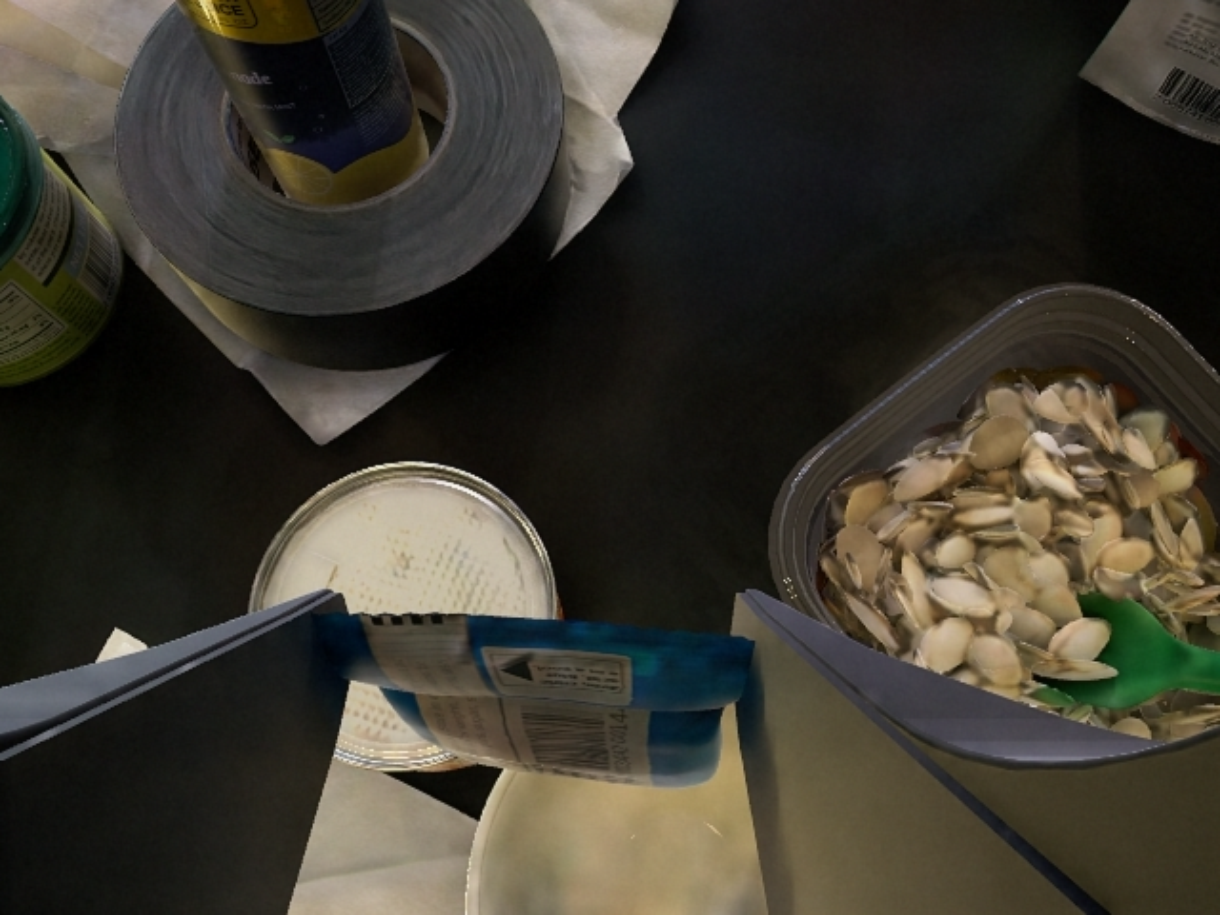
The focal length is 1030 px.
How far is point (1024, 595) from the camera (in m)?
0.296
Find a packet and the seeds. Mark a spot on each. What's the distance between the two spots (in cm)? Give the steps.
Packet: at (561, 671), depth ≈ 12.0 cm
Seeds: at (1030, 649), depth ≈ 29.1 cm
Difference in the image plane ≈ 12.8 cm
Depth difference = 29.1 − 12.0 = 17.1 cm
Distance = √(difference in the image plane² + depth difference²) = √(12.8² + 17.1²) = 21.4 cm
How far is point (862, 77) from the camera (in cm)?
41.0
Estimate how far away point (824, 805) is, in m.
0.082
